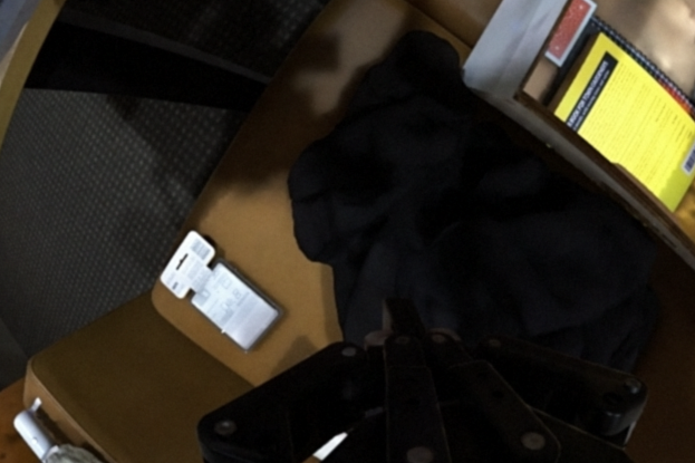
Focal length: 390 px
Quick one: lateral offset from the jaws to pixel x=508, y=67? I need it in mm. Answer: right by 84 mm
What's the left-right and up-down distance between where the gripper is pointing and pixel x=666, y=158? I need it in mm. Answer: right by 362 mm / up by 84 mm
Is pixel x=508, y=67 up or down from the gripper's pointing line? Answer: up
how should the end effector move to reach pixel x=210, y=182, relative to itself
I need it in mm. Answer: left by 196 mm / up by 23 mm / forward by 380 mm
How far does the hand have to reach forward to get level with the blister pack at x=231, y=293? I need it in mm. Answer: 329 mm
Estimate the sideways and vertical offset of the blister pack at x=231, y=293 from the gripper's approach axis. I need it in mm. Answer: left by 163 mm / down by 123 mm
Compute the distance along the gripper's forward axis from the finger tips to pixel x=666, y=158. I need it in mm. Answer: 185 mm
